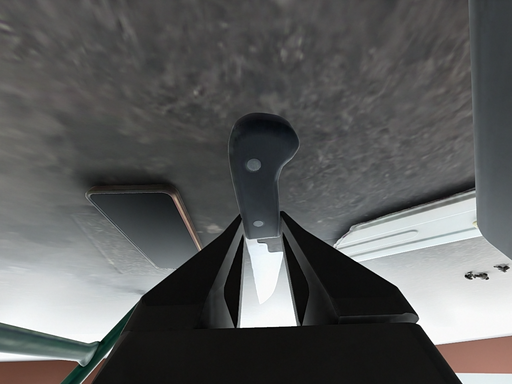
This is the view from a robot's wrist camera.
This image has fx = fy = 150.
**vertical distance from gripper axis to the white fan blade at (452, 219) (gripper frame)? Tell me briefly.**
Approximately 49mm down.

**Looking at the image, how far left or right of the fingertips is the black phone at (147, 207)? Tell me briefly.**
From here, 119mm to the left.

**Along the gripper's pointing direction, would the white fan blade at (452, 219) lie beyond a 31mm advance?**
yep

